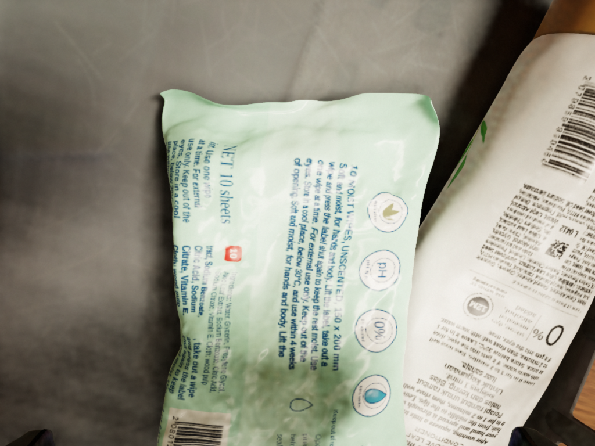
the green wet wipes packet near [335, 234] z distance from camera	127 millimeters.
the spot at pixel [140, 396] observed depth	152 millimeters.
the spot at pixel [375, 296] to the green wet wipes packet near [335, 234] dist	23 millimeters.
the spot at pixel [221, 128] camera depth	132 millimeters.
depth to the spot at pixel [434, 104]	161 millimeters.
